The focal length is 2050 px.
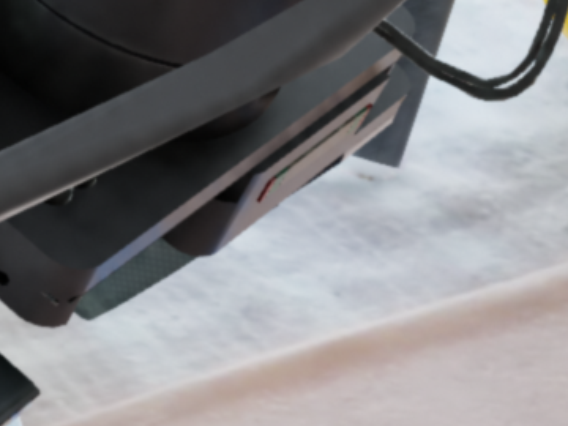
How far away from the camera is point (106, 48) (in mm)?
290

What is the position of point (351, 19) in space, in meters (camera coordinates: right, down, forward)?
(0.006, -0.016, 0.176)

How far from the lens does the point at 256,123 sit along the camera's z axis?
1.036 feet

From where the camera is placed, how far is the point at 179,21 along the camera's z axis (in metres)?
0.286

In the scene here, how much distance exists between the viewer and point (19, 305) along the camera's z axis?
0.932 ft

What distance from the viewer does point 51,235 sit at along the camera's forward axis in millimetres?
280

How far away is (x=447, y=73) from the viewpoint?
0.292 metres

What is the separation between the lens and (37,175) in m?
0.168

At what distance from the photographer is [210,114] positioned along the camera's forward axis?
0.172 m

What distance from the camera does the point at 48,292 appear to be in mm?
281
